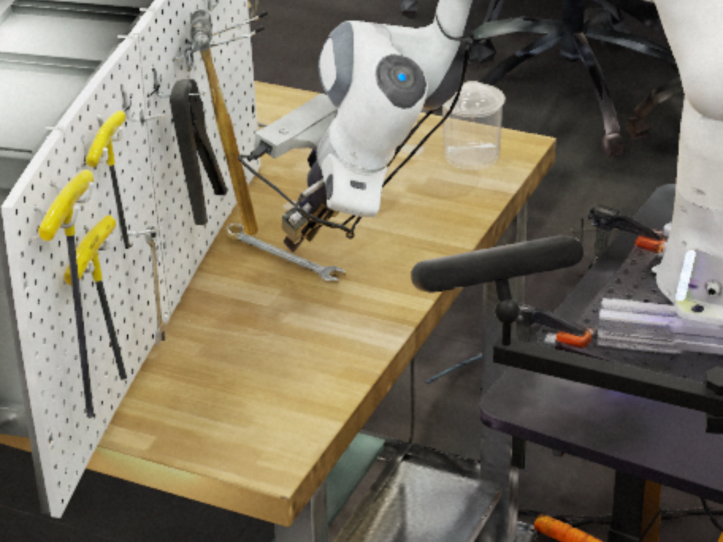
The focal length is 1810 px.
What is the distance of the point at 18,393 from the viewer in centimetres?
212.7

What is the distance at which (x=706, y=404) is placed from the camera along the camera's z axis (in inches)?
69.07

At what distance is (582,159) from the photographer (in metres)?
4.17

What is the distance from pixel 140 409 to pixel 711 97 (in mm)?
771

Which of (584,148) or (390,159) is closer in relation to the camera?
(390,159)

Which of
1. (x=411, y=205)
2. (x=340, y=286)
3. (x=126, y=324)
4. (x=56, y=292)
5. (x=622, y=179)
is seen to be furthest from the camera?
(x=622, y=179)

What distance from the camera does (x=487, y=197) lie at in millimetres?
2599

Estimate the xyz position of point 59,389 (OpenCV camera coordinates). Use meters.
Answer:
(-0.334, 0.131, 2.000)

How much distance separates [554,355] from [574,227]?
6.959 feet

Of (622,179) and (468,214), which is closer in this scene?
(468,214)

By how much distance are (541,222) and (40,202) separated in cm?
217.4

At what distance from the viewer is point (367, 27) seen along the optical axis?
225.4cm

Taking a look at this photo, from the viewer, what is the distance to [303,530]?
2.19 metres

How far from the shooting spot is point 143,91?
7.149ft

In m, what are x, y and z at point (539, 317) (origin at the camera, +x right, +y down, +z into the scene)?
(0.224, 0.059, 2.281)

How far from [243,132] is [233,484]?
680mm

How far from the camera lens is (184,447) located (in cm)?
213.5
